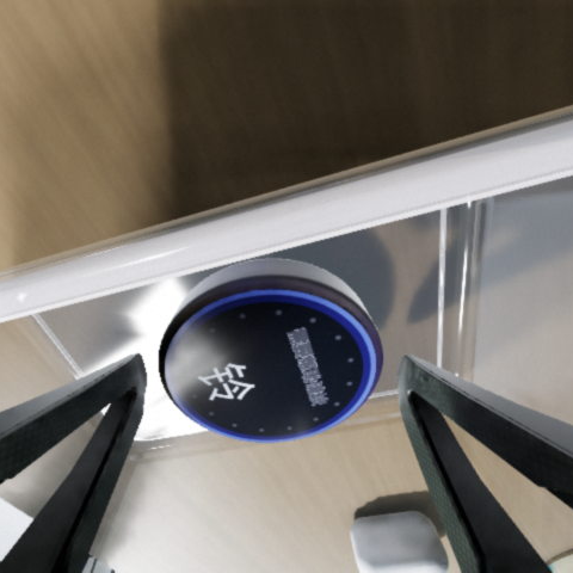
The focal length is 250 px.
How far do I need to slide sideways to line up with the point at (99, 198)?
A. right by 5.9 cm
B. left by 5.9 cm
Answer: B. left by 5.9 cm
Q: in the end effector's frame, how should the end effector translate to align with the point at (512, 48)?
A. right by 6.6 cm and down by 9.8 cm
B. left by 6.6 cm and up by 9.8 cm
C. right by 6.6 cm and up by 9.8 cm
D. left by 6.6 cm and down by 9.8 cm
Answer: C. right by 6.6 cm and up by 9.8 cm
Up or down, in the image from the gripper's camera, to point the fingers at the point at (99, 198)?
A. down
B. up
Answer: B. up
